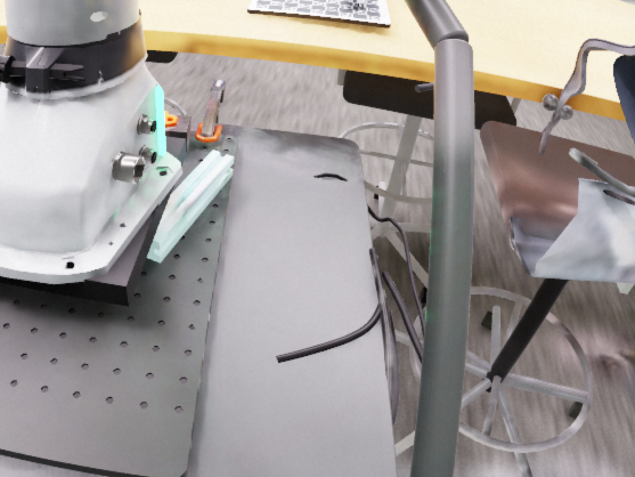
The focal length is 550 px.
Tell me how far it is between the chair at (583, 212) and the spot at (269, 239).
[a] 0.087 m [b] 0.154 m [c] 0.272 m [d] 0.479 m
=> d
Could you estimate how far the spot at (122, 194) is from the camera?
[a] 0.423 m [b] 0.233 m
=> a
Looking from the camera, how much further away is the chair at (583, 212) than the spot at (269, 239)?
[a] 0.200 m [b] 0.659 m [c] 0.363 m [d] 0.110 m
=> a
From where this photo was taken, how far away is the spot at (596, 23)?
[a] 0.644 m [b] 3.063 m [c] 1.083 m [d] 1.821 m
=> c
How far is it from the spot at (312, 32) over to the spot at (65, 349)?
[a] 0.755 m [b] 1.131 m [c] 0.504 m [d] 0.337 m
=> c
